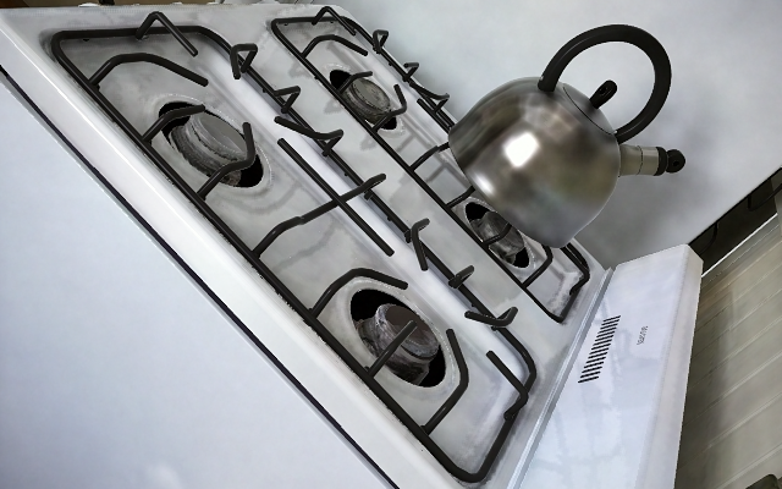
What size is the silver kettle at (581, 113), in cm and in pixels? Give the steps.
Actual span ~ 24.5 cm
Opposite edges: (490, 205), (656, 39)
Apparent span = sqrt((656 - 490)**2 + (205 - 39)**2) = 235 px
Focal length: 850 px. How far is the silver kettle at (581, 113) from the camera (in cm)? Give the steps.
Distance from the camera = focal length * actual span / apparent span = 850 * 24.5 / 235 = 88.6 cm
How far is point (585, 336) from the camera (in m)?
0.894
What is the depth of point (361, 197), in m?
0.813
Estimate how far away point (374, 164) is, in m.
0.860
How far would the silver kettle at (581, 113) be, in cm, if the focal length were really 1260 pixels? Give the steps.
Distance from the camera = focal length * actual span / apparent span = 1260 * 24.5 / 235 = 131.4 cm
